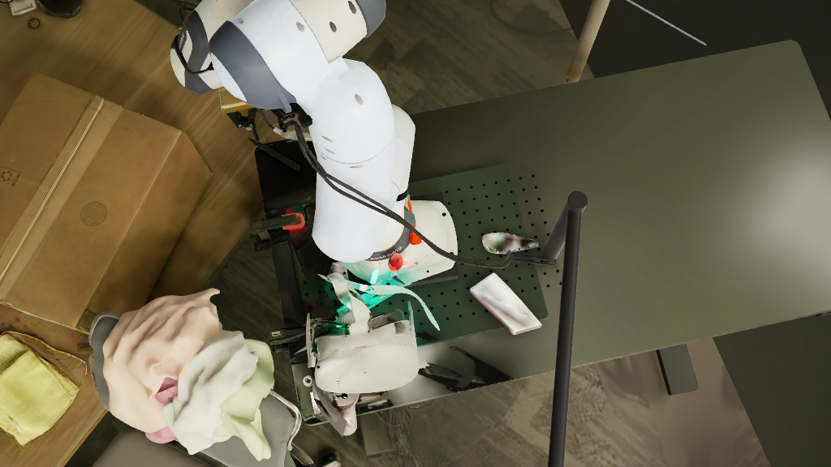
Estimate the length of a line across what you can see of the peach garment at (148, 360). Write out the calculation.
Actual size ≈ 27.2 cm
Edges: (116, 417), (186, 295)
Size in pixels = sqrt((186 - 116)^2 + (417 - 295)^2) = 141 px
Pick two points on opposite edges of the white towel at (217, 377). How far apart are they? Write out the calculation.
Actual size ≈ 24.5 cm
Edges: (185, 447), (240, 331)
Size in pixels = sqrt((240 - 185)^2 + (447 - 331)^2) = 128 px
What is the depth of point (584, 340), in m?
1.560
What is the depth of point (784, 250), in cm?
161.5
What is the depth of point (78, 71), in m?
2.028
